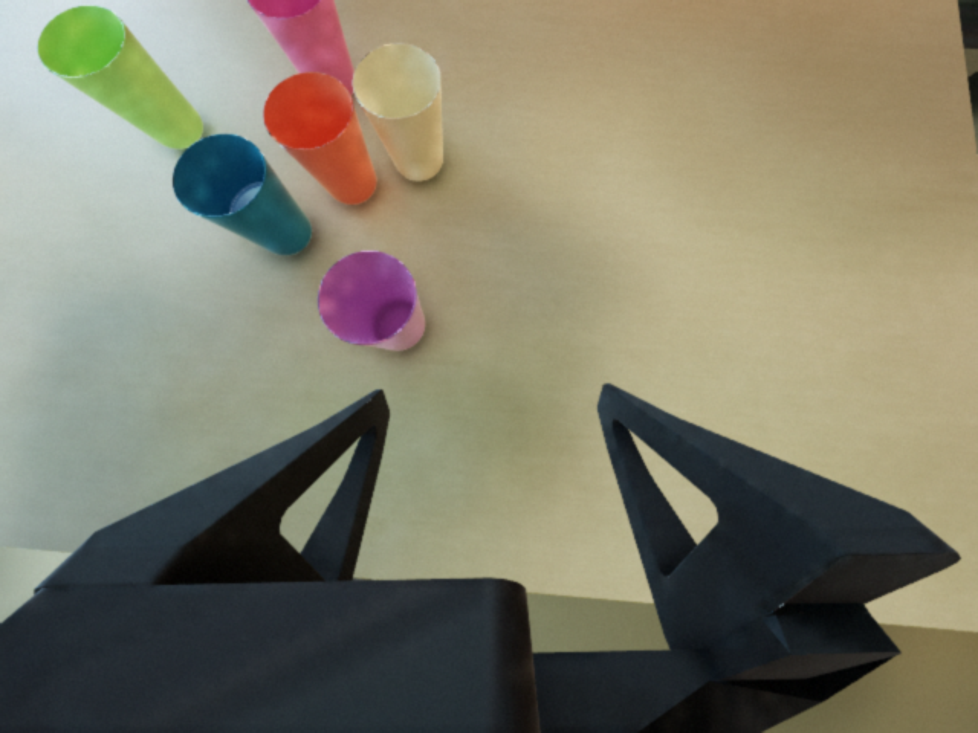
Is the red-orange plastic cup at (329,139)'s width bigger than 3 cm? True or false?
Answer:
True
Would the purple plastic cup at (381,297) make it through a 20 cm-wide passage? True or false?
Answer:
True
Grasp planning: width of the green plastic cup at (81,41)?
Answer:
6.8 cm
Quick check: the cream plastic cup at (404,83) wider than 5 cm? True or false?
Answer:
True
